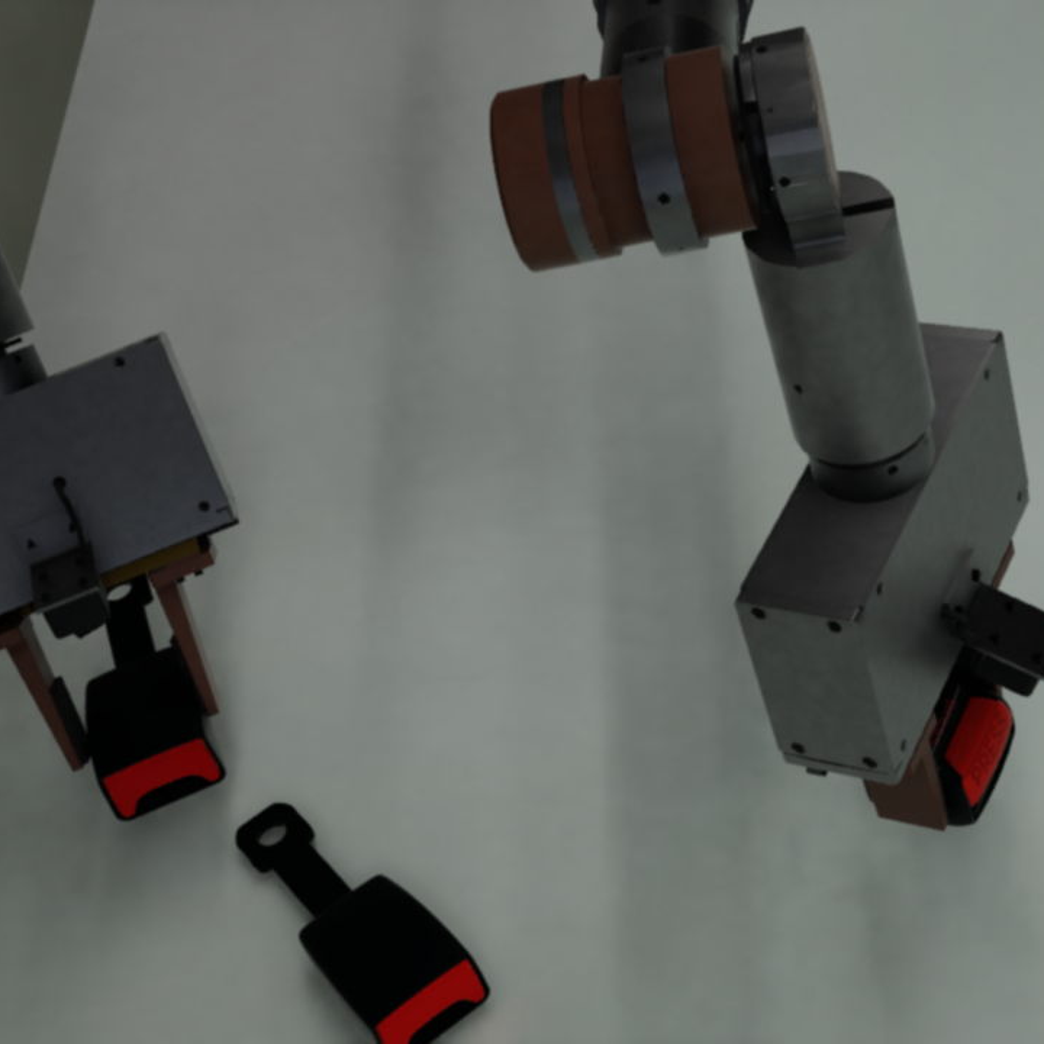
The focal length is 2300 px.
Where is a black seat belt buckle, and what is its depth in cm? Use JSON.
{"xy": [421, 960], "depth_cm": 90.8}
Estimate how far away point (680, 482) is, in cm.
112.1
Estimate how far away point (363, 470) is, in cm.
118.9
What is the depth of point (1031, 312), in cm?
114.6
